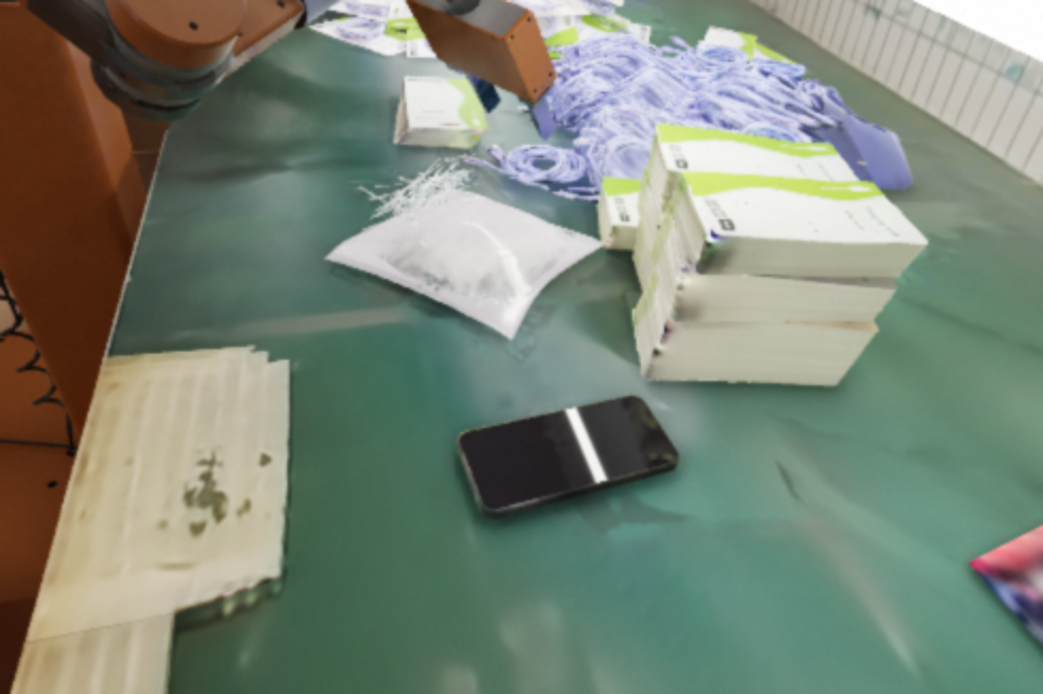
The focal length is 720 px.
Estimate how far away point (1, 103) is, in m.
0.740
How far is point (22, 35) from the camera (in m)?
0.711
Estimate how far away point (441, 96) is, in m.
1.007
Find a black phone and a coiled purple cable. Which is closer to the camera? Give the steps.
Black phone: pixel (624, 435), depth ≈ 56.0 cm
Coiled purple cable: pixel (554, 154), depth ≈ 90.4 cm
Comparison: 56.0 < 90.4
Closer to the camera: black phone
